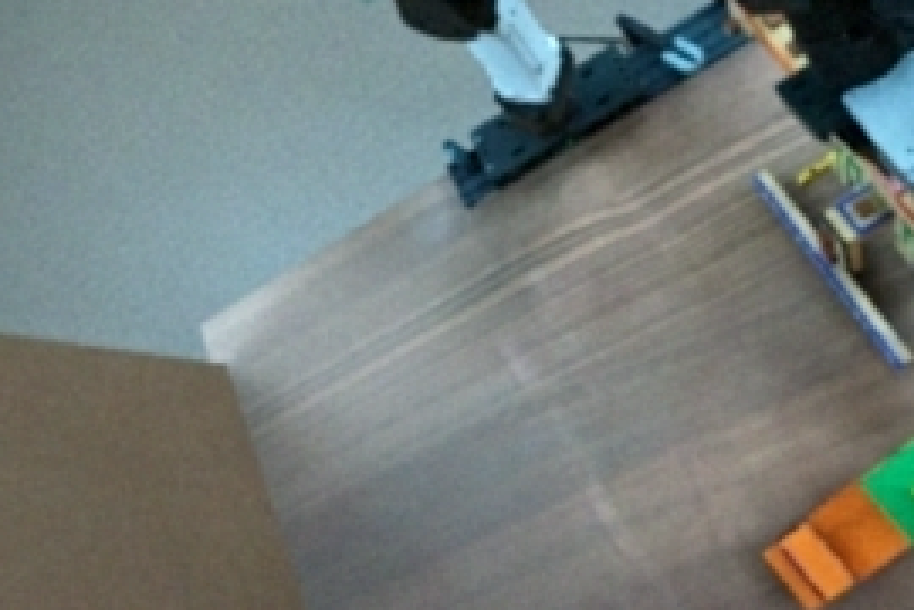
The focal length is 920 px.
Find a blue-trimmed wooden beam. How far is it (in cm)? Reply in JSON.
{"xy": [888, 343], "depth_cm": 85.2}
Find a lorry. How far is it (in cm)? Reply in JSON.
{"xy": [837, 530], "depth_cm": 83.3}
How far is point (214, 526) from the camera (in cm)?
102.9
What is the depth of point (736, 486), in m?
0.91
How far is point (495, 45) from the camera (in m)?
0.80
